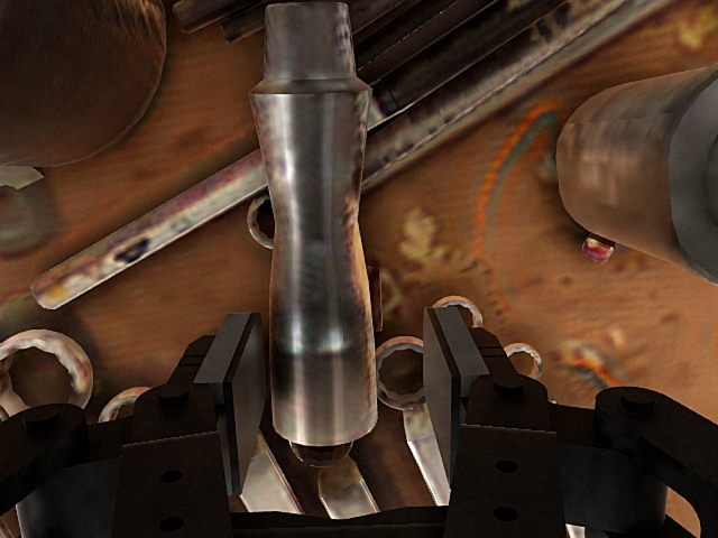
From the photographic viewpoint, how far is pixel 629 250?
0.17 m

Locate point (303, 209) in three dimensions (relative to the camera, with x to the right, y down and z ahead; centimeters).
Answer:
(-1.1, -1.2, 14.1)

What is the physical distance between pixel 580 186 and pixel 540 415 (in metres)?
0.06

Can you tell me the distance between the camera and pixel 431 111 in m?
0.16

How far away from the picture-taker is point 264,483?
0.17 metres

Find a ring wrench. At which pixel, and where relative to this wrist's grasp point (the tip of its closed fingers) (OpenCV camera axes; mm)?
(512,348), offset (40, -1, 18)

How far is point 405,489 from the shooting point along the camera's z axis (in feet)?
0.60

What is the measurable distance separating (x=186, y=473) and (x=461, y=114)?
4.31 inches

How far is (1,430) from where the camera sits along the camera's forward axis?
0.336 feet

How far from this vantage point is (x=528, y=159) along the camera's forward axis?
0.551 ft

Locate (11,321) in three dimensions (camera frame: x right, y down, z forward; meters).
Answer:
(-0.085, 0.013, 0.173)

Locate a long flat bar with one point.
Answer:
[167, 220]

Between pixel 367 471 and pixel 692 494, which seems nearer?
pixel 692 494

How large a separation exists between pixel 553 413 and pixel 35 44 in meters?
0.10

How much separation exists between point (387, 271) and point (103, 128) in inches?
2.84

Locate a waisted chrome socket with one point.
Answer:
[315,313]

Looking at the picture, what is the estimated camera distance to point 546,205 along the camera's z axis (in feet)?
0.56

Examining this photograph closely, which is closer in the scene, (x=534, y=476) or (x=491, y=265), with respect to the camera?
(x=534, y=476)

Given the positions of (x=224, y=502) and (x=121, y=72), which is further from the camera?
(x=121, y=72)

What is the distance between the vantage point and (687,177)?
105 millimetres
